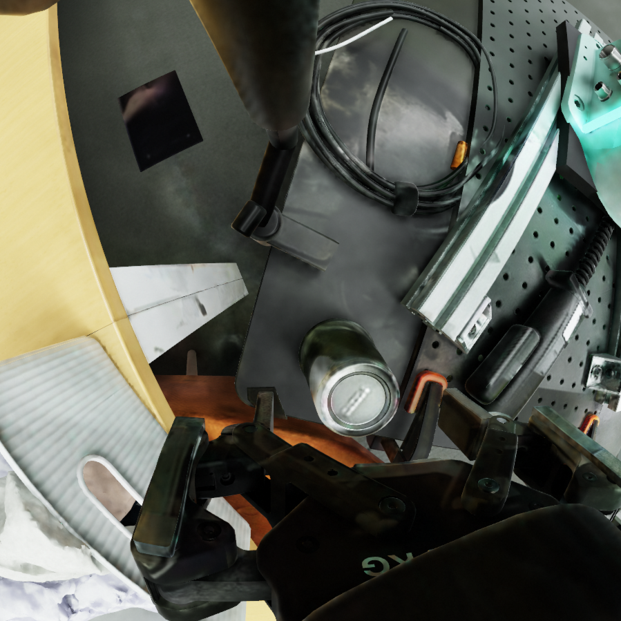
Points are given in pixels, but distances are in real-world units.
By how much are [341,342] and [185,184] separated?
94.5 cm

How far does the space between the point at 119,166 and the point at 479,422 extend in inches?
47.58

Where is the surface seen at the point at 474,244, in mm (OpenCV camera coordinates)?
(117, -47, 208)

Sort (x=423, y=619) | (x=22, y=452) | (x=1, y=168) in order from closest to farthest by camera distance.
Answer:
(x=423, y=619)
(x=22, y=452)
(x=1, y=168)

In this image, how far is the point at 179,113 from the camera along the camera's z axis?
894 millimetres

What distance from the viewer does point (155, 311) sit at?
0.35 m

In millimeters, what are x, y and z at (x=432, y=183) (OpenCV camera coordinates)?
(102, -106, 244)

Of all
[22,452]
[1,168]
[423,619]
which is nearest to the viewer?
[423,619]

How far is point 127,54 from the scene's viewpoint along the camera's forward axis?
0.83 metres

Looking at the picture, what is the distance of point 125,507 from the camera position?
0.25 metres

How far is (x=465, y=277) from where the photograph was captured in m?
0.22

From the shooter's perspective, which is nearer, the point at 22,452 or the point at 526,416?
the point at 22,452

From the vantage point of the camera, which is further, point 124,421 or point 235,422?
point 235,422

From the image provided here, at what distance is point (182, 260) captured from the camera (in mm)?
972

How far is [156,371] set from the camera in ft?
3.35

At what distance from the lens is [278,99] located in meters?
0.09

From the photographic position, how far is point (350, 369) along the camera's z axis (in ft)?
0.56

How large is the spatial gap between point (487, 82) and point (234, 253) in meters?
0.86

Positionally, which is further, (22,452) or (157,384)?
(157,384)

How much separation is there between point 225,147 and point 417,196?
89.1cm

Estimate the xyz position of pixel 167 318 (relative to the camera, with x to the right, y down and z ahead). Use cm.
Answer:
(-17.7, 0.9, 37.4)

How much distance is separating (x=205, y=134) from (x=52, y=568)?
1110 mm

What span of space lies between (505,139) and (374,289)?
0.20 metres
